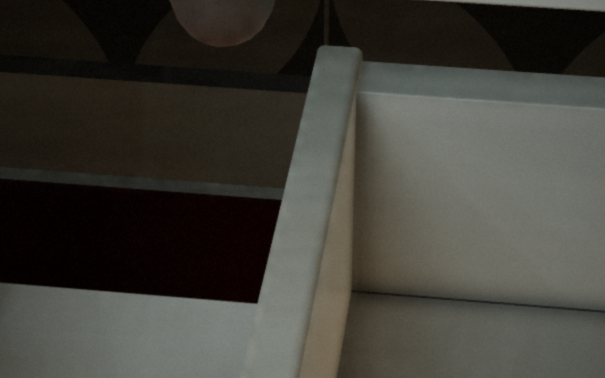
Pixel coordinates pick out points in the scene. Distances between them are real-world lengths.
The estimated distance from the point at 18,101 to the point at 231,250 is 27cm.
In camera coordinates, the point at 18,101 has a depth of 100cm.
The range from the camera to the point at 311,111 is 46cm.
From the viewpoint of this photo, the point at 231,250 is 77cm away.
